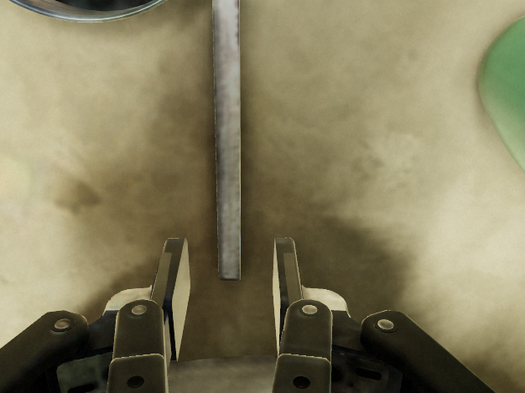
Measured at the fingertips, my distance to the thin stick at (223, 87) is 59mm.
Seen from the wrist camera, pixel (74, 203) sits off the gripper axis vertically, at 8mm up.
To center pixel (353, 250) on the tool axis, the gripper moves 49mm right and 13mm down.
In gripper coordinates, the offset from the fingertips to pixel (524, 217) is 115mm right, 2mm up and 30mm forward.
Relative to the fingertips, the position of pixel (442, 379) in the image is lower.
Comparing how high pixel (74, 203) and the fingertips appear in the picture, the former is higher.
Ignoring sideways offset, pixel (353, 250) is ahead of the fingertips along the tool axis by 29mm.
